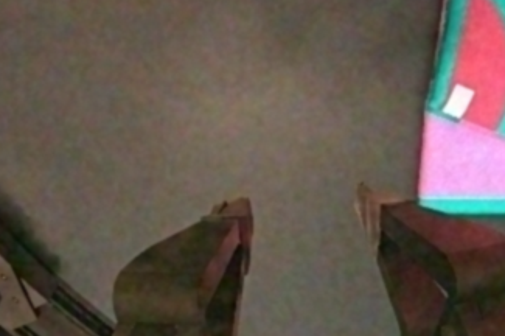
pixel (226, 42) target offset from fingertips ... 3.7 centimeters to the left; 4.9 centimeters up; 7.6 centimeters forward
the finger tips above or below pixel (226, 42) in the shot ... below
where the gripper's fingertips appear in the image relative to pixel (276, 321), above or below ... above
